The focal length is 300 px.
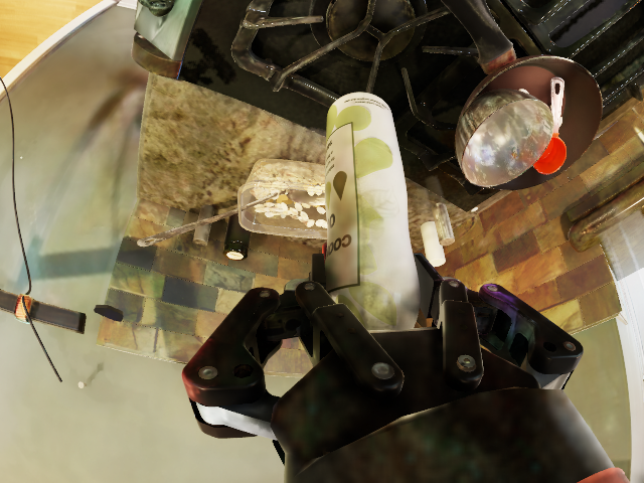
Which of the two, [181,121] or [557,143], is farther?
[181,121]

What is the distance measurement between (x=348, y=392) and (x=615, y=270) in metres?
0.759

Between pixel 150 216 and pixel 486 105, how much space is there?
564 millimetres

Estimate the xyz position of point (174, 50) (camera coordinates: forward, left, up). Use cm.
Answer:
(26.8, 17.2, 22.3)

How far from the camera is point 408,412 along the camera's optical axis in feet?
0.213

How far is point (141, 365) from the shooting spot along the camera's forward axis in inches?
15.90

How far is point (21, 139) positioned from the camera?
1.302 feet

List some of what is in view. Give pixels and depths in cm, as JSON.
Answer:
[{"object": "grate", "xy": [529, 15], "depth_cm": 18.4}, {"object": "small cylinder", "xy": [442, 236], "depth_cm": 50.6}, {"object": "silver metal bowl", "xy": [485, 160], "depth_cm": 31.0}]

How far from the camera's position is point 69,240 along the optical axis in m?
0.411

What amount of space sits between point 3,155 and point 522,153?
3.085ft

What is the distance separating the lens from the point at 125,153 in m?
0.543

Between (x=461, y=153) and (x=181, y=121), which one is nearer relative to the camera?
(x=461, y=153)

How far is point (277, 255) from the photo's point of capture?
62.7cm

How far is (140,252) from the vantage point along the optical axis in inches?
18.49

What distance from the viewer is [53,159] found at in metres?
0.437

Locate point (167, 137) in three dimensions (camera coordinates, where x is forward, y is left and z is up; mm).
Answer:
(390, 234, 158)

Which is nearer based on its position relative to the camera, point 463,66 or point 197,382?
point 197,382

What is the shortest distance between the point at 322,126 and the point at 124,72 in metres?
0.691
